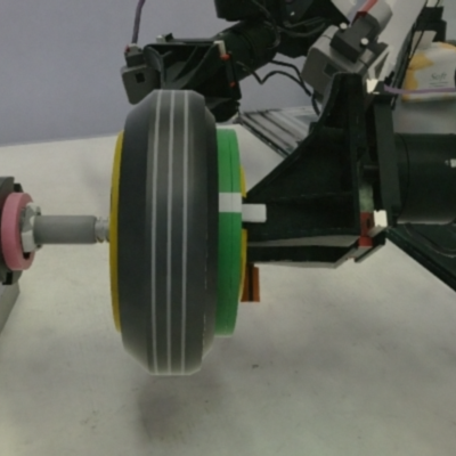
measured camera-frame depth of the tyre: 25.3 cm
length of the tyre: 14.8 cm
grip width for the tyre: 4.8 cm
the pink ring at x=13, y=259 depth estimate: 31.8 cm
